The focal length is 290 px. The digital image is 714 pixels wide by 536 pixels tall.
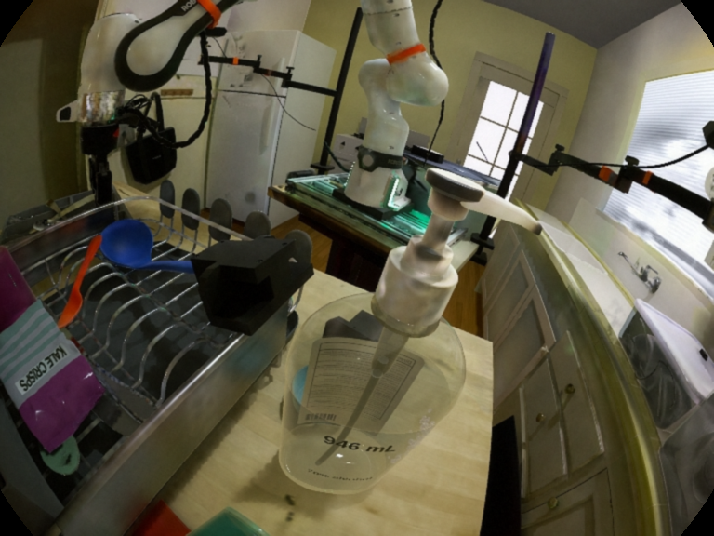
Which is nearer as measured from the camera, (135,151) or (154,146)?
(135,151)

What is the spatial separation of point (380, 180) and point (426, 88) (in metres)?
0.257

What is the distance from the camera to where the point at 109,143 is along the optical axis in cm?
31.5

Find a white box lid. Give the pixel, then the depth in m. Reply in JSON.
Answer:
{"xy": [672, 335], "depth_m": 0.415}

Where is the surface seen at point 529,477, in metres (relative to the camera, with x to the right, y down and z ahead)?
(0.500, 0.608, 0.577)

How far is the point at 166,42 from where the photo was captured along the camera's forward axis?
0.227 meters

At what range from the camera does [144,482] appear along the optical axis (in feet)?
0.350

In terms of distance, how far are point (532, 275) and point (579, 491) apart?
3.523 ft

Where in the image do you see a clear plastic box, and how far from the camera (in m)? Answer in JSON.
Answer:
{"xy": [655, 363], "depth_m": 0.377}

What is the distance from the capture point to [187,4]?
214 mm

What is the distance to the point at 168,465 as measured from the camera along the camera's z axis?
0.427 ft

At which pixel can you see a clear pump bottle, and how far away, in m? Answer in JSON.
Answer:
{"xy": [341, 389], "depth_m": 0.115}

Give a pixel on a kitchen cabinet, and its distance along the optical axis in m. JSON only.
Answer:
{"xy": [545, 460], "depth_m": 0.561}

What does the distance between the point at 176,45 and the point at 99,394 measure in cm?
39.5

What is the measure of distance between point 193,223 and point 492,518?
1.032 metres

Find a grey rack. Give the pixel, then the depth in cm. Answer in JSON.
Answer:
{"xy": [134, 488], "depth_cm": 9.7}

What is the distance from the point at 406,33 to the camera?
1.543 feet

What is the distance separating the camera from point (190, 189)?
341mm

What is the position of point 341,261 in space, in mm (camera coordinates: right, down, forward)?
(-43, -19, 802)

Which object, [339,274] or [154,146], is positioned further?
[154,146]

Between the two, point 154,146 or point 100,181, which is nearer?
point 100,181

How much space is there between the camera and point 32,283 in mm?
201
